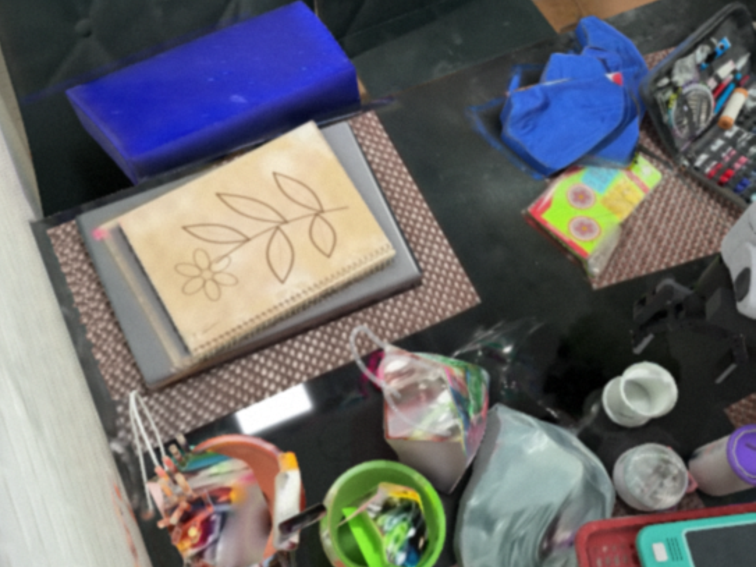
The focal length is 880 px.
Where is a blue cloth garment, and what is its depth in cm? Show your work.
Location: (567, 131)
Endpoints: (534, 168), (640, 55)
Size in the image = √((640 - 534)² + (168 - 55)²) = 155 px
Real size ≈ 21.4 cm
Depth = focal length × real size / size in the image = 880 × 21.4 / 155 = 121.5 cm
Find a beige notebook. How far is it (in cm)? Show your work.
Location: (281, 215)
Endpoints: (156, 291), (356, 190)
Size in the image = √((356 - 156)² + (291 - 190)²) = 224 px
Real size ≈ 27.6 cm
Depth = focal length × real size / size in the image = 880 × 27.6 / 224 = 108.4 cm
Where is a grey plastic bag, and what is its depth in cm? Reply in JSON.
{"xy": [526, 488], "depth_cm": 95.4}
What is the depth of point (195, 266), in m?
1.040
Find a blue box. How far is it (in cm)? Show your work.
Location: (183, 103)
Endpoints: (96, 141), (342, 51)
Size in the image = √((342 - 96)² + (141 - 51)²) = 262 px
Real size ≈ 34.3 cm
Depth = focal length × real size / size in the image = 880 × 34.3 / 262 = 115.2 cm
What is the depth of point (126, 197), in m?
1.115
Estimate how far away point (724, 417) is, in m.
1.065
